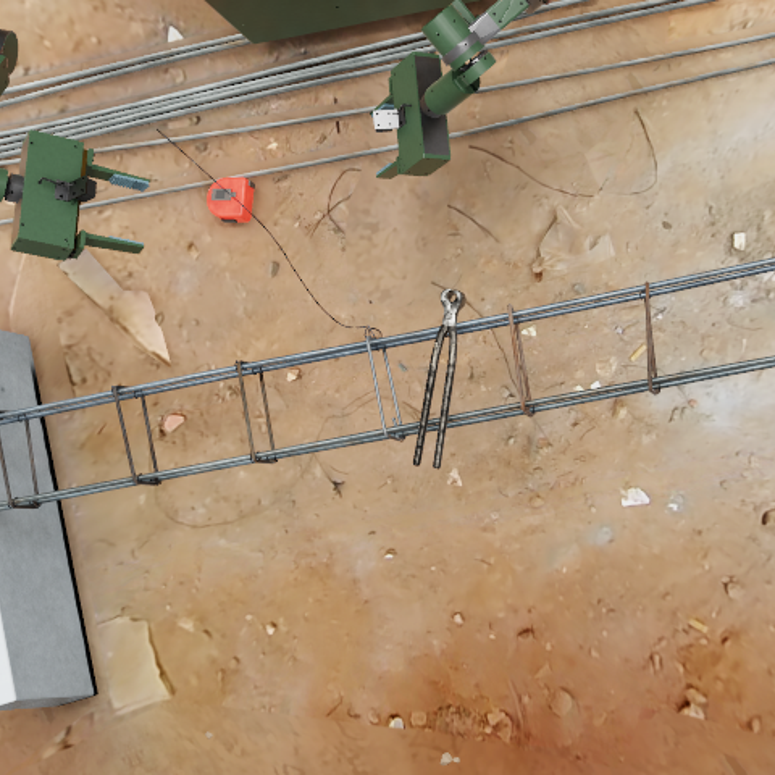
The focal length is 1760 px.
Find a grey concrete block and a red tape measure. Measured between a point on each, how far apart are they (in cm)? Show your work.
Grey concrete block: pixel (29, 567), depth ≈ 269.1 cm
Red tape measure: pixel (242, 192), depth ≈ 278.3 cm
Offset across the image ≈ 66.2 cm
Depth offset = 278.3 − 269.1 = 9.2 cm
Distance = √(offset across the image² + depth offset²) = √(66.2² + 9.2²) = 66.8 cm
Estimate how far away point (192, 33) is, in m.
2.897
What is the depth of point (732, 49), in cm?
265.2
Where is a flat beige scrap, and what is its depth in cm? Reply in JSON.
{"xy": [133, 322], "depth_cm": 283.2}
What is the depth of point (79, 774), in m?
2.728
